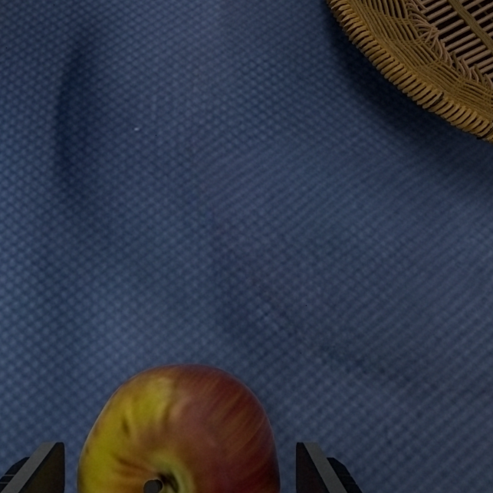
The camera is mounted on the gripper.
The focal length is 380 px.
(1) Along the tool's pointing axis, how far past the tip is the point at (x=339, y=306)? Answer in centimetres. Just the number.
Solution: 6.0
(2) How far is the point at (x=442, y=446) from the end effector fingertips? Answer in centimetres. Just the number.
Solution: 13.5
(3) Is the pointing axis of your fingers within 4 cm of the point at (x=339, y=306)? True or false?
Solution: false
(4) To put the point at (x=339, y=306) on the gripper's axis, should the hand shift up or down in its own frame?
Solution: up
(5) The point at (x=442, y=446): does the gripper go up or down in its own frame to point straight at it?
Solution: down
